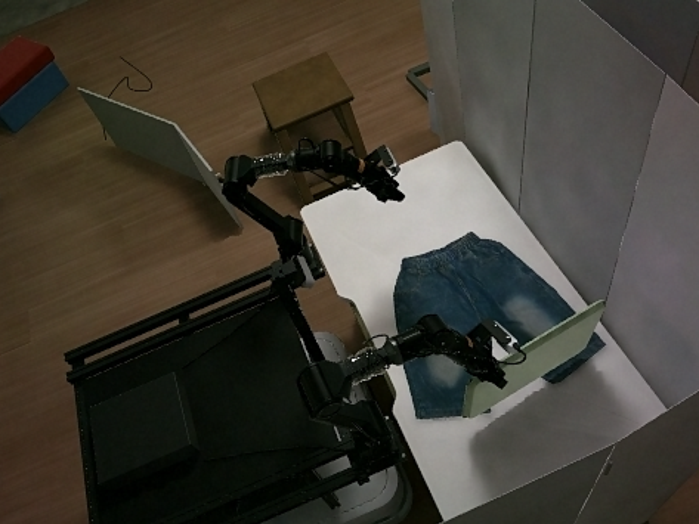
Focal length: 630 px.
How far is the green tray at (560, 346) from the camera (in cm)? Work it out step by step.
Physical span ≈ 36.9 cm
Edge pixels: (464, 403), (599, 319)
Span in pixels = √((599 - 464)² + (403 - 319)²) = 159 px
Depth = focal length × physical span / span in pixels = 630 × 36.9 / 159 = 146.2 cm
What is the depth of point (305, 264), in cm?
142.0
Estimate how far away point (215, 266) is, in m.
2.975
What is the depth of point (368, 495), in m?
1.944
